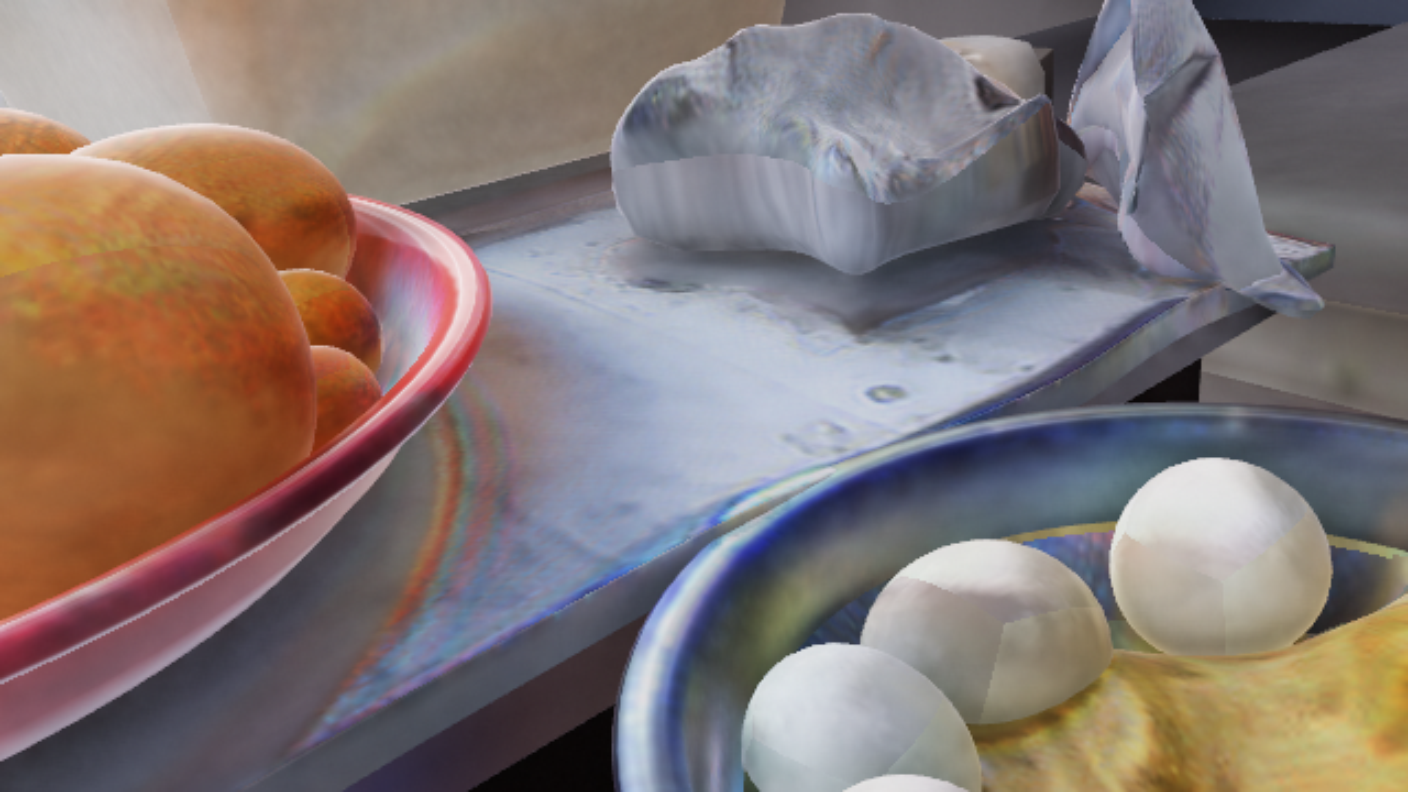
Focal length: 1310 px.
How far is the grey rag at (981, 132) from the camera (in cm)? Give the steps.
Physical size ~ 20.4 cm
Endpoints: (633, 99), (1249, 159)
Apparent size = sqrt((1249 - 633)**2 + (159 - 99)**2) = 619 px
Depth = focal length * physical size / apparent size = 1310 * 20.4 / 619 = 43.2 cm
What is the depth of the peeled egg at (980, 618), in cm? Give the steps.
Physical size ~ 4.3 cm
Endpoints: (909, 565), (1077, 691)
Apparent size = sqrt((1077 - 909)**2 + (691 - 565)**2) = 210 px
Depth = focal length * physical size / apparent size = 1310 * 4.3 / 210 = 26.8 cm
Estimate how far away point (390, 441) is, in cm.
24.8
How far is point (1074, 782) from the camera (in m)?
0.249
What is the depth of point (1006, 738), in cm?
25.9
